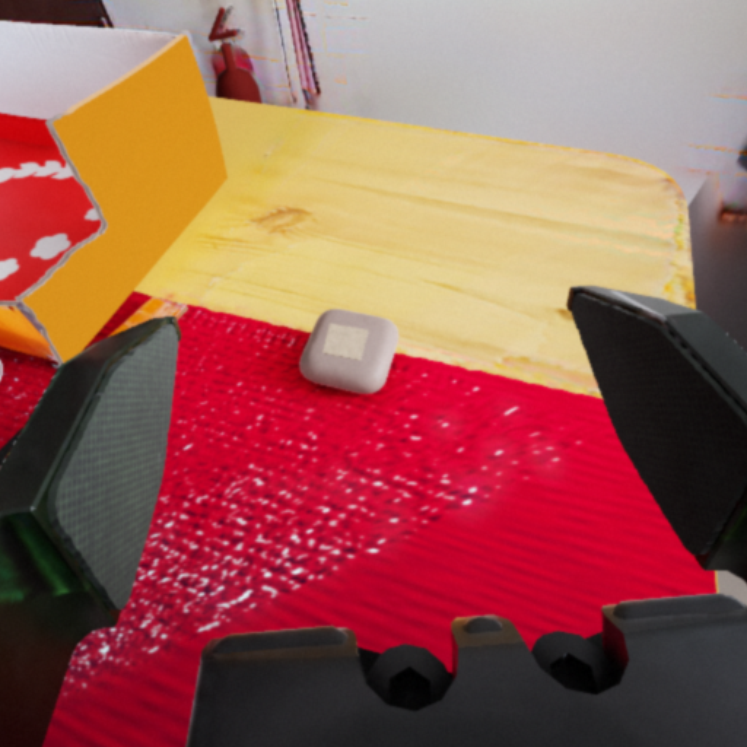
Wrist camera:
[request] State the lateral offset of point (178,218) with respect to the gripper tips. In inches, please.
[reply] 5.0 inches left, roughly.
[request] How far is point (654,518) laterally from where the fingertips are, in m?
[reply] Looks like 0.141 metres right.
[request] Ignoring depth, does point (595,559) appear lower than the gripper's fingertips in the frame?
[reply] Yes.
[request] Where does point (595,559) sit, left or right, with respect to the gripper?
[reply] The answer is right.
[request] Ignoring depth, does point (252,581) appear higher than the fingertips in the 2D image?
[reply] No.
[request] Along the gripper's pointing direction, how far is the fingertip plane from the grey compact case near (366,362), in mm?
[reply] 132 millimetres forward.
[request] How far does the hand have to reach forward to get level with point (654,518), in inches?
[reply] 1.8 inches more.
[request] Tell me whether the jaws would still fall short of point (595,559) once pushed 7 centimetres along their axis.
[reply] no
